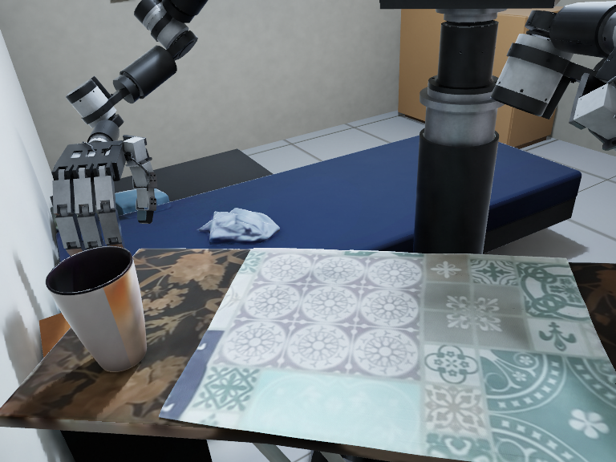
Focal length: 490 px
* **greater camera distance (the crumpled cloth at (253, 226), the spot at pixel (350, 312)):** crumpled cloth at (253, 226)
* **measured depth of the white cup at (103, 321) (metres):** 0.520
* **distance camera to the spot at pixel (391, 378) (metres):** 0.530
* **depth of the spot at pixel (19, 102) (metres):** 2.387
